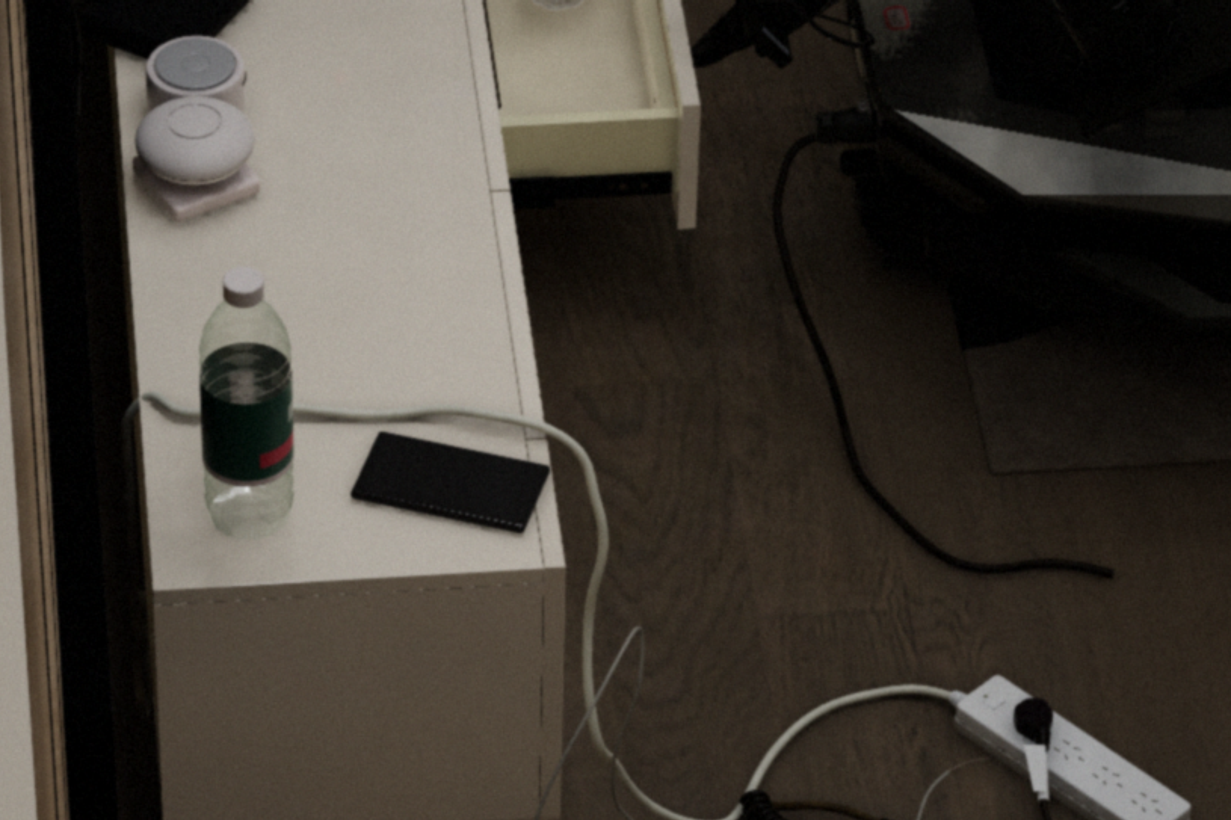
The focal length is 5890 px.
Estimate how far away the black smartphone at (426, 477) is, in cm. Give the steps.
Actual size ≈ 13.8 cm
Endpoints: (364, 464), (537, 500)
Size in pixels = √((537 - 364)² + (500 - 464)²) = 177 px
Distance from the camera = focal length · actual size / size in pixels = 5890 · 13.8 / 177 = 459.2 cm
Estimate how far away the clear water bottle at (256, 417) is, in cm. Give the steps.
Actual size ≈ 6.8 cm
Endpoints: (200, 419), (292, 417)
Size in pixels = √((292 - 200)² + (419 - 417)²) = 92 px
Distance from the camera = focal length · actual size / size in pixels = 5890 · 6.8 / 92 = 435.3 cm
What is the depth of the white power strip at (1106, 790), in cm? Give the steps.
Actual size ≈ 6.1 cm
Endpoints: (1087, 819), (1127, 761)
Size in pixels = √((1127 - 1087)² + (819 - 761)²) = 70 px
Distance from the camera = focal length · actual size / size in pixels = 5890 · 6.1 / 70 = 513.3 cm
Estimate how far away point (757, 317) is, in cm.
529.7
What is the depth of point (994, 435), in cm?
517.1
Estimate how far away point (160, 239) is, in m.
4.705
